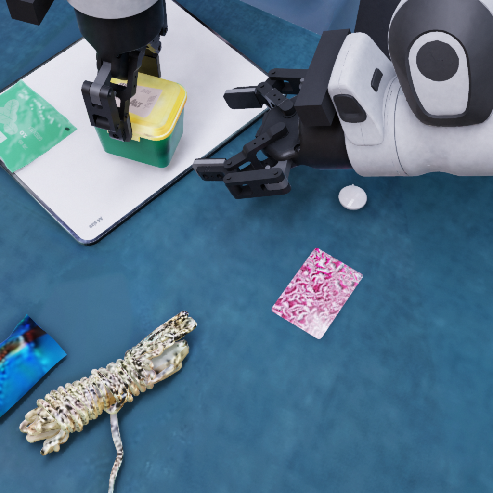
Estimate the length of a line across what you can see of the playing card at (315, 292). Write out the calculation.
Actual span ≈ 5.6 cm
Edge pixels: (294, 277), (340, 309)
Span in pixels = sqrt((340 - 294)^2 + (309 - 277)^2) = 56 px
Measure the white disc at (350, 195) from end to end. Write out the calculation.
Actual span ≈ 2.9 cm
Edge pixels: (343, 188), (362, 207)
Span in pixels = sqrt((362 - 343)^2 + (207 - 188)^2) = 27 px
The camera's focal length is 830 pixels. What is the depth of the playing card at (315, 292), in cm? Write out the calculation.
Distance from the camera = focal length * actual span / span in pixels = 830 * 5.6 / 56 = 83.0 cm
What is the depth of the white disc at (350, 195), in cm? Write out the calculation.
Distance from the camera = focal length * actual span / span in pixels = 830 * 2.9 / 27 = 89.1 cm
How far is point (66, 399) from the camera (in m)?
0.72
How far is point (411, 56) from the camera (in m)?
0.63
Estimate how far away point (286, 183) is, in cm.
75.5
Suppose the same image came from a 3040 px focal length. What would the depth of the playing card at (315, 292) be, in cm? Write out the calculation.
Distance from the camera = focal length * actual span / span in pixels = 3040 * 5.6 / 56 = 304.0 cm
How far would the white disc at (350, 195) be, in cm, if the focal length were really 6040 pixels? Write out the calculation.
Distance from the camera = focal length * actual span / span in pixels = 6040 * 2.9 / 27 = 648.7 cm
